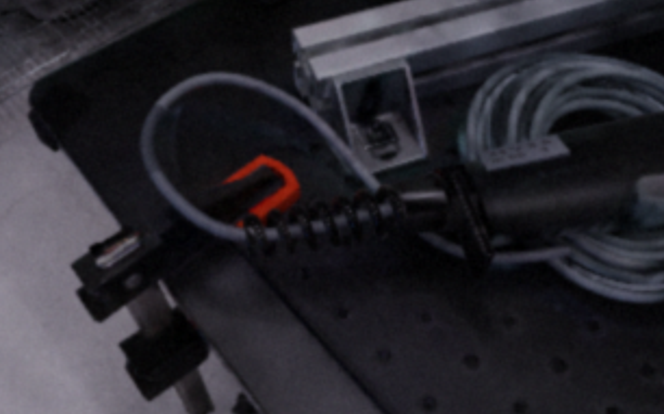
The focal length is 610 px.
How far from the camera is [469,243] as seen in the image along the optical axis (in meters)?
0.24

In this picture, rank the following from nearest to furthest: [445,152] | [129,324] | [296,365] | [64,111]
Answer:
[296,365] < [445,152] < [64,111] < [129,324]

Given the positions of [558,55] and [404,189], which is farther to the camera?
[558,55]

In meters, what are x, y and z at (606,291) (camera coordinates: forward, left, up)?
(0.267, -0.118, -0.036)

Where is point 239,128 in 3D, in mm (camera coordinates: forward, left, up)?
(334, 51, 43)

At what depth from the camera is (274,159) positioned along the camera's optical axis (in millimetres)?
313

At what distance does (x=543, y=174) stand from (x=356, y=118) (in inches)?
4.13

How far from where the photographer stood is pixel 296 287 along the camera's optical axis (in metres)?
0.28

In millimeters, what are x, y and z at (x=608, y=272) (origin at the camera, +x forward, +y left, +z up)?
(267, -119, -28)

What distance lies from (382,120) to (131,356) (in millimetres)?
178

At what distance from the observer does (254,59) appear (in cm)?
36.2

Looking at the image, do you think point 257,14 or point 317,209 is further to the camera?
point 257,14

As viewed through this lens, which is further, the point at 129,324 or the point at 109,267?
the point at 129,324

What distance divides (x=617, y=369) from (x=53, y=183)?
117.6 cm

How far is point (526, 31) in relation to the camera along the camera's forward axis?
1.056ft

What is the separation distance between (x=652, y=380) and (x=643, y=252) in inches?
2.09

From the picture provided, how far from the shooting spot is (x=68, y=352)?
1.03 meters

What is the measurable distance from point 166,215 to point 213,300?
0.160ft

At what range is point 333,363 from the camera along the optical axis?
0.27 m

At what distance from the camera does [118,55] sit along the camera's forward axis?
36.2 cm

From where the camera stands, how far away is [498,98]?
31.9cm

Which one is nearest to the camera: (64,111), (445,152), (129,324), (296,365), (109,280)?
(109,280)

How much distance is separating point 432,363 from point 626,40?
0.24 meters
